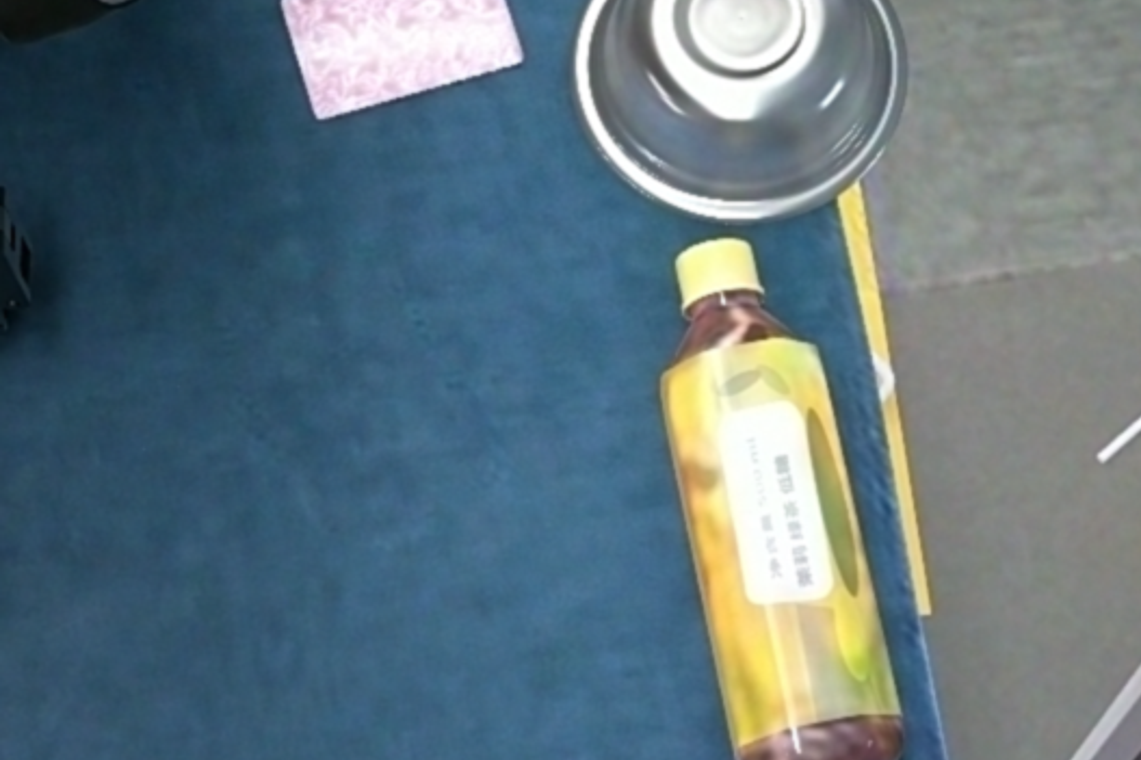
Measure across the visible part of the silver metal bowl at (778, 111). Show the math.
Real size ≈ 13.5 cm
Edges: (569, 70), (907, 70)
Size in the image = 907 - 569 = 338 px
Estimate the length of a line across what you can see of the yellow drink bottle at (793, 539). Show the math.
Real size ≈ 6.1 cm
Edges: (695, 561), (859, 525)
Size in the image = √((859 - 695)² + (561 - 525)²) = 168 px
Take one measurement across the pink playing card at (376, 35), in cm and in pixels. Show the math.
Real size ≈ 8.6 cm
Edges: (298, 58), (503, 0)
Size in the image = √((503 - 298)² + (58 - 0)²) = 213 px
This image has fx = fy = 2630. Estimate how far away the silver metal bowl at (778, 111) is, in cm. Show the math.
Depth = focal length × real size / size in the image = 2630 × 13.5 / 338 = 105.0 cm
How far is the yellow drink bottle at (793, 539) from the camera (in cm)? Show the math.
Depth = focal length × real size / size in the image = 2630 × 6.1 / 168 = 95.5 cm
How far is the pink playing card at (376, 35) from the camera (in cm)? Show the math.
Depth = focal length × real size / size in the image = 2630 × 8.6 / 213 = 106.2 cm
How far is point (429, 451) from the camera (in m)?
1.012
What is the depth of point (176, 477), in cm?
100.9
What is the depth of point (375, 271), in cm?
103.2
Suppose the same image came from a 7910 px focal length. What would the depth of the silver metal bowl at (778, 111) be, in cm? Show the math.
Depth = focal length × real size / size in the image = 7910 × 13.5 / 338 = 315.9 cm
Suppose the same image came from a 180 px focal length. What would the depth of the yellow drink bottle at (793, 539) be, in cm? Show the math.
Depth = focal length × real size / size in the image = 180 × 6.1 / 168 = 6.5 cm
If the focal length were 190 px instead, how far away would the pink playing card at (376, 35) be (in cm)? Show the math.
Depth = focal length × real size / size in the image = 190 × 8.6 / 213 = 7.7 cm
